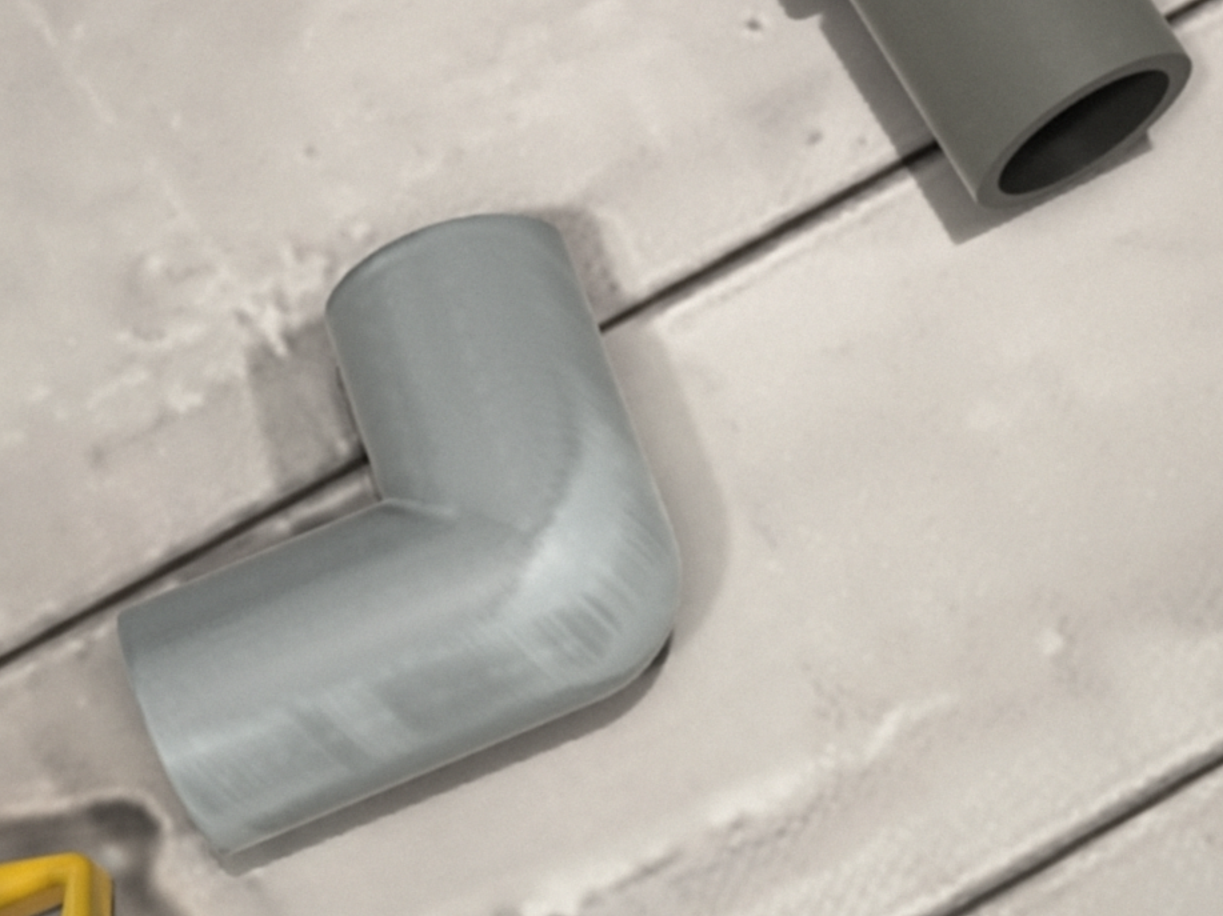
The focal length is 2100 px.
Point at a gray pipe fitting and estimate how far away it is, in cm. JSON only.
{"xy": [1011, 20], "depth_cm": 23.4}
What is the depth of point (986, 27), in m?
0.235
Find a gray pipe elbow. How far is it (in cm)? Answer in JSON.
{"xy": [574, 571], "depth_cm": 21.8}
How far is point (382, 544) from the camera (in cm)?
22.0
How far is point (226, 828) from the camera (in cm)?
22.2
